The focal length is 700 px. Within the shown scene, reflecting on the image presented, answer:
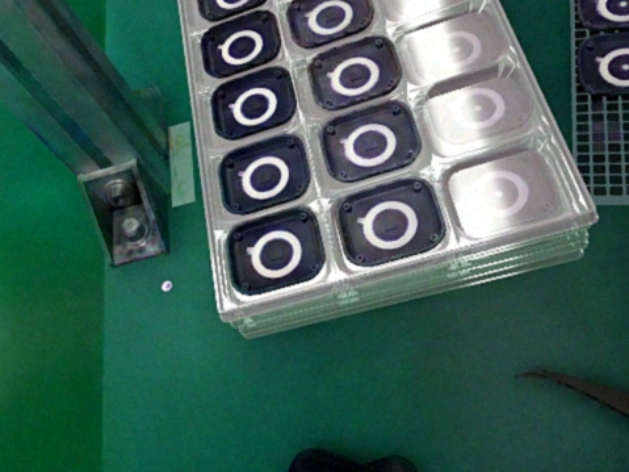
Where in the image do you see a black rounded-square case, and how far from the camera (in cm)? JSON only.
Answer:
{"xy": [294, 253], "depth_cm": 31.1}

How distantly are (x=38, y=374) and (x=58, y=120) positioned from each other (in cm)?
14.1

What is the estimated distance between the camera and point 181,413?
336 mm

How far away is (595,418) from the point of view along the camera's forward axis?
29.5 centimetres

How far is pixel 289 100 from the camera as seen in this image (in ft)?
1.15

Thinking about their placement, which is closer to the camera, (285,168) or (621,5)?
(285,168)

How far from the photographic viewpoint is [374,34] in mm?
350

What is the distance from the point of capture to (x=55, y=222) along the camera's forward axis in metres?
0.42

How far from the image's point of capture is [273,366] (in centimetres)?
33.6

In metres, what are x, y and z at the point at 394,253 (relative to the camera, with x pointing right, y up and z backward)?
(0.034, -0.007, -0.300)

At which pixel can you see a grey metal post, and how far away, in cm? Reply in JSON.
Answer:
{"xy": [0, 34], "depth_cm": 27.8}

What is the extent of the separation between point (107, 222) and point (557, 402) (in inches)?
9.66

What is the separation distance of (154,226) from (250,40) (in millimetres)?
114

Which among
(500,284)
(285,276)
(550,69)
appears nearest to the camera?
(285,276)

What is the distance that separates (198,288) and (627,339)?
7.94 inches

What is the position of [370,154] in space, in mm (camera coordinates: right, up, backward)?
(26, 38, -325)

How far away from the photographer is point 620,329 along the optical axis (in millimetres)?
308

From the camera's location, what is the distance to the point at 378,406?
316mm

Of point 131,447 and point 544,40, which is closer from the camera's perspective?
point 131,447
